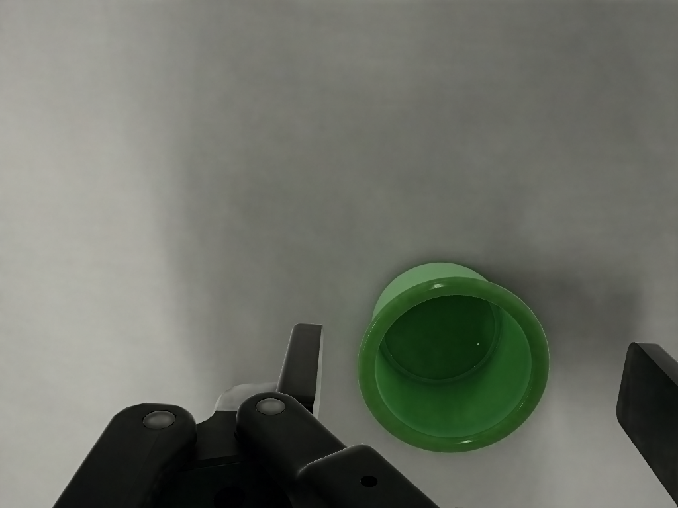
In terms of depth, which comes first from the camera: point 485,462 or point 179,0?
point 179,0

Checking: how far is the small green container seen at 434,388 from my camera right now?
around 22.3 centimeters

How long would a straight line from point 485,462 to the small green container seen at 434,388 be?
around 4.0 centimeters

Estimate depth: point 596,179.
around 21.0 centimeters

